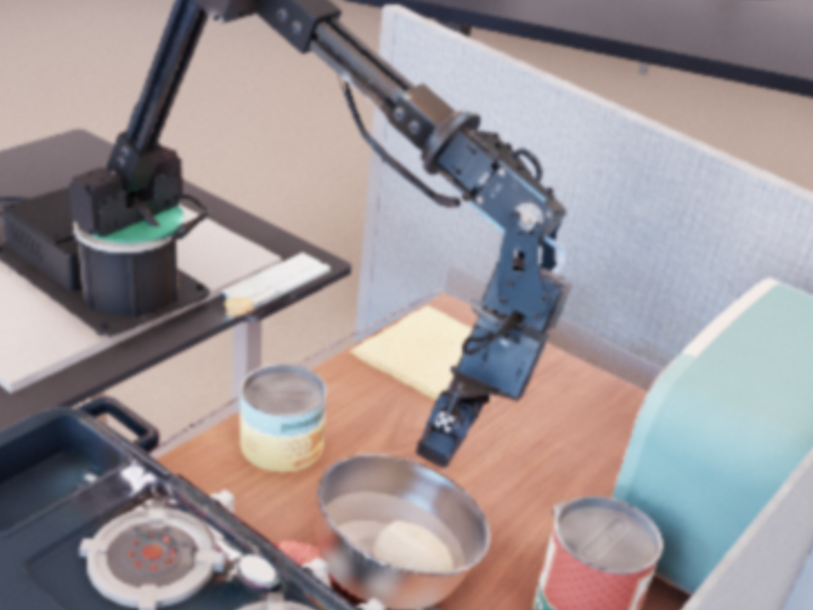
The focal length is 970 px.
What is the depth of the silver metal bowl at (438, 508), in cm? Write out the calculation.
Physical size ≈ 11.7 cm
Opposite edges: (317, 531), (489, 531)
Apparent size = 489 - 317 = 172 px
Depth = focal length · physical size / apparent size = 970 · 11.7 / 172 = 66.0 cm
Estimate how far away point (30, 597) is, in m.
0.57
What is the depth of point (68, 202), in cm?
96.6
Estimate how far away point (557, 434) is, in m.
0.81
